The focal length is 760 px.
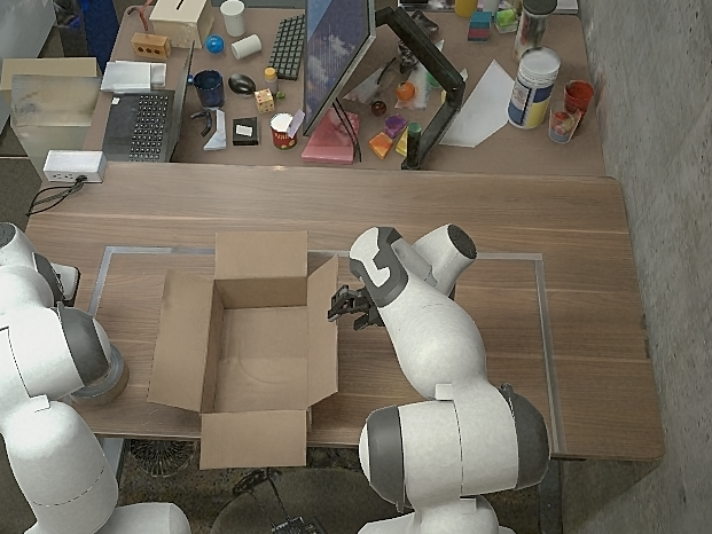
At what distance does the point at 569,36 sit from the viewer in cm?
239.8

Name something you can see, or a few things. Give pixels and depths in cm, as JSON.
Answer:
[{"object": "tumbler", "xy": [541, 8], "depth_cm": 215.7}, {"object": "dark blue mug", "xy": [206, 93], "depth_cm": 217.9}, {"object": "cream wooden box", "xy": [169, 21], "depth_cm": 229.9}, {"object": "brown cardboard box", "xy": [275, 326], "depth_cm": 172.1}, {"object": "laptop", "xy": [140, 112], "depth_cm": 222.1}, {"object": "wipes canister", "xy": [538, 93], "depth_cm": 207.9}]

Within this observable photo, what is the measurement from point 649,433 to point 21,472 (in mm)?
1216

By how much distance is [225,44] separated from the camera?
7.860 feet

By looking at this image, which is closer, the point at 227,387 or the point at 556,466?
the point at 227,387

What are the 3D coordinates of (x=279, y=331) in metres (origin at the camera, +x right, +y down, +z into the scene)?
(-0.173, 0.146, 1.713)

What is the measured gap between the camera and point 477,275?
1795 mm

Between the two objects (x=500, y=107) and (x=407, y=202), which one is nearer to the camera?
(x=407, y=202)

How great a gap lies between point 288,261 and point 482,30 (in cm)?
113.5

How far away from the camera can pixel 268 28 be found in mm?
2433

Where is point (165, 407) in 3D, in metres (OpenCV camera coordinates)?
(-0.408, 0.301, 1.627)

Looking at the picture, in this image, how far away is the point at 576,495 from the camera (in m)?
2.197

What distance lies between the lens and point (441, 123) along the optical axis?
6.894 ft

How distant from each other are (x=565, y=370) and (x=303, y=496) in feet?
3.597

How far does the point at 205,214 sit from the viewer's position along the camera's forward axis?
1898mm

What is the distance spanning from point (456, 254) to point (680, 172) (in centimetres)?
64.7

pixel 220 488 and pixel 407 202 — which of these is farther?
pixel 220 488

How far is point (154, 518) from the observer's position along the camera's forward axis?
43.74 inches
